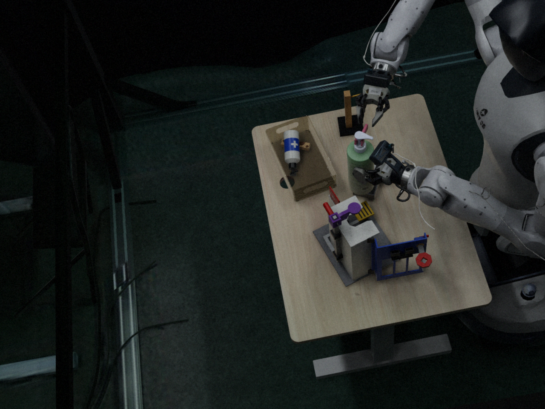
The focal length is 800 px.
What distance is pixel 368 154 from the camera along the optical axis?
2.295 meters

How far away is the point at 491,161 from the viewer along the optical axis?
7.439 ft

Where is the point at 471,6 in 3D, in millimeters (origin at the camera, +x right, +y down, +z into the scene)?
(557, -556, 2254)

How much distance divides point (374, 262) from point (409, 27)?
26.77 inches

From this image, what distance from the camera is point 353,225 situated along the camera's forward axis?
250.0 cm

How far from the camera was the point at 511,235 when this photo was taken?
2223 mm

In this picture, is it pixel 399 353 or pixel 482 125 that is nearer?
pixel 482 125

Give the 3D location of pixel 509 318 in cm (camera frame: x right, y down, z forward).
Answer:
(77.6, 37.4, 262.5)

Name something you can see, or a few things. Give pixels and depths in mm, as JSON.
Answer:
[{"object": "red octagonal knob", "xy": [420, 250], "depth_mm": 2229}, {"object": "small bottle", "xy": [290, 153], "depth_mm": 2605}, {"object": "white box-shaped stand", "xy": [360, 244], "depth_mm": 2236}]

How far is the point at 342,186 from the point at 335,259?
26.7 centimetres

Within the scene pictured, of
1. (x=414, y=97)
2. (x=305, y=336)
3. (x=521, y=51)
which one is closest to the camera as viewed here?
(x=521, y=51)

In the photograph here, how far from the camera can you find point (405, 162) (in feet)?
7.550

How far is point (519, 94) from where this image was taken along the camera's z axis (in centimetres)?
203.6

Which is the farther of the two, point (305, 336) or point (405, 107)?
point (405, 107)

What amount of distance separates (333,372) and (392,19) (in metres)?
1.292

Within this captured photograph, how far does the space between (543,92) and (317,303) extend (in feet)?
2.877

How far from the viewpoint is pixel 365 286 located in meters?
2.395

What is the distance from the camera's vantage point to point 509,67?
2095 millimetres
